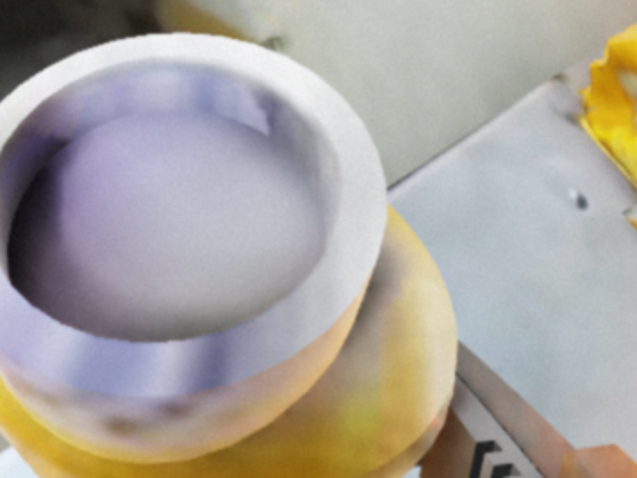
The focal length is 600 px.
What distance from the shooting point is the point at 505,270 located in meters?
0.273

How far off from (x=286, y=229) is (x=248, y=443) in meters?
0.019

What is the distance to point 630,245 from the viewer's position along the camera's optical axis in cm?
30.0

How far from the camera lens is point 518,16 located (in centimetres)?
79.7

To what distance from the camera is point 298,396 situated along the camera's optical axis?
4.8 cm

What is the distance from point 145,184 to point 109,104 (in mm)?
10

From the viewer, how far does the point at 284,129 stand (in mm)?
59

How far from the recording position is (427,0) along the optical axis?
90.2cm

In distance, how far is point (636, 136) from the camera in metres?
0.314

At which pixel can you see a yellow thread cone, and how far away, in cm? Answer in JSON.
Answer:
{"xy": [207, 375], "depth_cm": 3.7}

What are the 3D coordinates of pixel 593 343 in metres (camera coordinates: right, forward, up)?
(0.129, 0.258, -0.043)

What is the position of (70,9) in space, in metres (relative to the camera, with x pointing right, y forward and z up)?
(-0.671, 1.545, 0.685)

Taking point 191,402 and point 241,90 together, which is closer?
point 191,402

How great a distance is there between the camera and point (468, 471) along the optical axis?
0.054 metres

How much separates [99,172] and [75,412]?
0.025 meters
